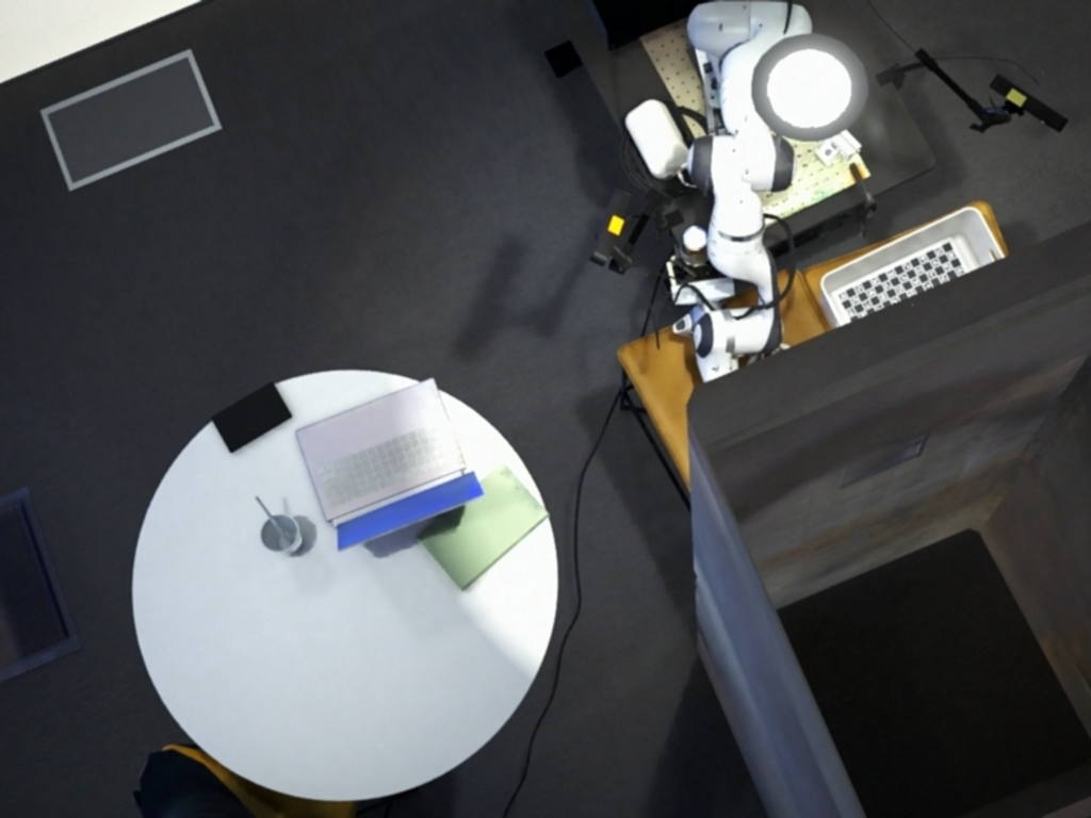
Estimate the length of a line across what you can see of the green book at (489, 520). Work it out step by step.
Actual size: about 23.3 cm
Endpoints: (439, 564), (526, 488)
Size in pixels = sqrt((526 - 439)^2 + (564 - 488)^2) = 116 px
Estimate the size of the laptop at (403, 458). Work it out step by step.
Actual size: about 30.8 cm
Endpoints: (316, 492), (455, 438)
Size in pixels = sqrt((455 - 316)^2 + (492 - 438)^2) = 149 px
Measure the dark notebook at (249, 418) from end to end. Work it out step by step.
Actual size: about 14.9 cm
Endpoints: (220, 435), (282, 399)
Size in pixels = sqrt((282 - 220)^2 + (435 - 399)^2) = 72 px
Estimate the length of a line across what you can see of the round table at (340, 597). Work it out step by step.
Actual size: about 88.3 cm
Endpoints: (191, 441), (482, 746)
Size in pixels = sqrt((482 - 191)^2 + (746 - 441)^2) = 422 px
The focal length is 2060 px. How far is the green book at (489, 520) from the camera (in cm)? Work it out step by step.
Distance = focal length * actual size / size in pixels = 2060 * 23.3 / 116 = 413.8 cm
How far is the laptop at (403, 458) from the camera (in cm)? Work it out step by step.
Distance = focal length * actual size / size in pixels = 2060 * 30.8 / 149 = 425.8 cm
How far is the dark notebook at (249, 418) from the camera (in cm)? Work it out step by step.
Distance = focal length * actual size / size in pixels = 2060 * 14.9 / 72 = 426.3 cm
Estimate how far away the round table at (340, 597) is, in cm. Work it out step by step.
Distance = focal length * actual size / size in pixels = 2060 * 88.3 / 422 = 431.0 cm
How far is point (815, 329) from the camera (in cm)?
455.3
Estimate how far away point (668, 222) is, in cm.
459.4
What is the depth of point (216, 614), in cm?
421.6
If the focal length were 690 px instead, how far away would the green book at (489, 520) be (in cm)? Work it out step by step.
Distance = focal length * actual size / size in pixels = 690 * 23.3 / 116 = 138.6 cm
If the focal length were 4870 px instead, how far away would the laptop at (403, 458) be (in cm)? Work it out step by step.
Distance = focal length * actual size / size in pixels = 4870 * 30.8 / 149 = 1006.7 cm
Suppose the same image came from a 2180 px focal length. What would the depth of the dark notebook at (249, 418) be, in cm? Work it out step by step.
Distance = focal length * actual size / size in pixels = 2180 * 14.9 / 72 = 451.1 cm
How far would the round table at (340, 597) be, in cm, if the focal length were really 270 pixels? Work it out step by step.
Distance = focal length * actual size / size in pixels = 270 * 88.3 / 422 = 56.5 cm
